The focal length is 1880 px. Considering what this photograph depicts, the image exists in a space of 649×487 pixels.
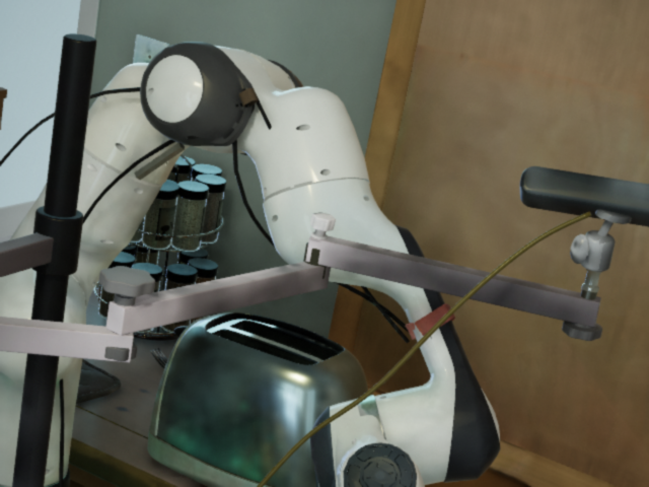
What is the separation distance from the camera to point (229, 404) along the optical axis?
87.14 inches

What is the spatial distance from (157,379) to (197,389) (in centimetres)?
34.2

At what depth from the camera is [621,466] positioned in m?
2.345

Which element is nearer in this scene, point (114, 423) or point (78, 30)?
point (114, 423)

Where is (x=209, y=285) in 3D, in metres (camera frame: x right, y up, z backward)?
(-0.102, -0.037, -1.659)

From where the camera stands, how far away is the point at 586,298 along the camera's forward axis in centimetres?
171.7

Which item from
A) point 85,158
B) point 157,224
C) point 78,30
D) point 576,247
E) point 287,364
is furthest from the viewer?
point 78,30

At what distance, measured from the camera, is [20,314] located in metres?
1.951

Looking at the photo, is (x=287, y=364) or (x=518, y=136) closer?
(x=287, y=364)

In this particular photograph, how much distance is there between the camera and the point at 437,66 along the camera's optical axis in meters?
2.441

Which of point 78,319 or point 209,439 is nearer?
point 78,319

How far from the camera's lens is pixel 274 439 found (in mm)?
2194

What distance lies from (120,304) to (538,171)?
408 mm

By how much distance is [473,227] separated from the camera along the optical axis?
2434 mm

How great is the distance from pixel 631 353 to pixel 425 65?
1.517 feet

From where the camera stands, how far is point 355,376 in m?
2.218

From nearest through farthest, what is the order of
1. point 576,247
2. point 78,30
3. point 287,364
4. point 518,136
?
point 576,247 → point 287,364 → point 518,136 → point 78,30

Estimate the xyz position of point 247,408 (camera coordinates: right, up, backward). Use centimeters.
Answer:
(-9.0, -19.3, -220.2)

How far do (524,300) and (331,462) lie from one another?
254mm

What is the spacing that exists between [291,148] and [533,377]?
0.671 metres

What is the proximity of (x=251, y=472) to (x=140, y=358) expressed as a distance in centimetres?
47.4

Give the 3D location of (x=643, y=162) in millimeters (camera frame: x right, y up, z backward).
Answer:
(389, 98, -2290)

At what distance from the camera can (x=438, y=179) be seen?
2456mm
